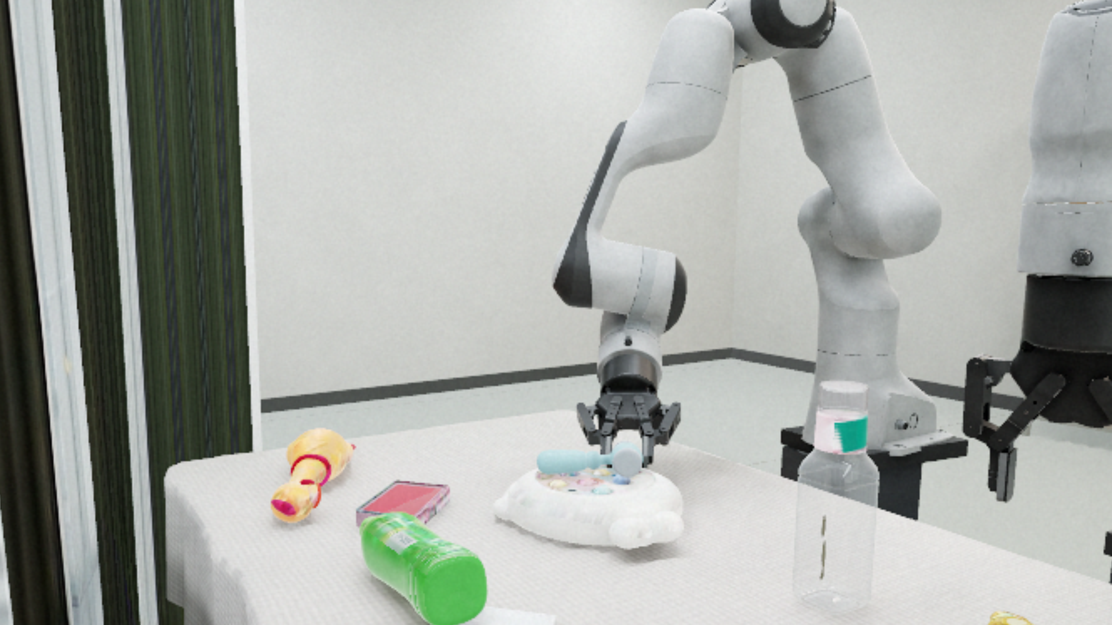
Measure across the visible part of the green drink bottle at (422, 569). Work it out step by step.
Actual size ~ 6.5 cm
Edge pixels: (401, 593), (448, 541)
Size in pixels = sqrt((448 - 401)**2 + (593 - 541)**2) = 70 px
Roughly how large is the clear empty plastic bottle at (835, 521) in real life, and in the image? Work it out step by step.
Actual size ~ 18.1 cm
Edge pixels: (829, 613), (843, 416)
Size in pixels = sqrt((843 - 829)**2 + (613 - 416)**2) = 197 px
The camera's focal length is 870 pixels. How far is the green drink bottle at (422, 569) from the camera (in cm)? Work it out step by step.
Depth = focal length * actual size / size in pixels = 870 * 6.5 / 70 = 80.8 cm
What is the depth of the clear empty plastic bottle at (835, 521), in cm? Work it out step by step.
Depth = focal length * actual size / size in pixels = 870 * 18.1 / 197 = 79.9 cm
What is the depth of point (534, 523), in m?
0.987
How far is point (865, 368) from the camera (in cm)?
125.5
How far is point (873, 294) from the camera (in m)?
1.246
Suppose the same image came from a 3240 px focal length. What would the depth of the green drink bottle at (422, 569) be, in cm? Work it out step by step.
Depth = focal length * actual size / size in pixels = 3240 * 6.5 / 70 = 300.9 cm
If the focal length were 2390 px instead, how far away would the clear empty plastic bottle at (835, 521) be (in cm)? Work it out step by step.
Depth = focal length * actual size / size in pixels = 2390 * 18.1 / 197 = 219.6 cm
